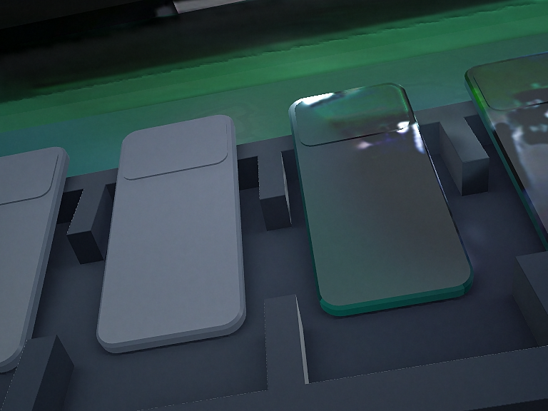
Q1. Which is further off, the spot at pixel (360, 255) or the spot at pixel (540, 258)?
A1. the spot at pixel (360, 255)

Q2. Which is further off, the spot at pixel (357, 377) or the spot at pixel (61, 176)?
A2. the spot at pixel (61, 176)

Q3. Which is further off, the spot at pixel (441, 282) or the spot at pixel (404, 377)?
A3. the spot at pixel (441, 282)

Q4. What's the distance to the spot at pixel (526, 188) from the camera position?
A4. 31.8 centimeters

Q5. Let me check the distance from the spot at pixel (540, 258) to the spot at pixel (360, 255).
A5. 8.4 centimeters

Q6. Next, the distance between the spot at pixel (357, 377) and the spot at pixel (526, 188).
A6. 15.0 centimeters

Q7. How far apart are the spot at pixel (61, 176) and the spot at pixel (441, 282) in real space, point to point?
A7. 24.9 centimeters

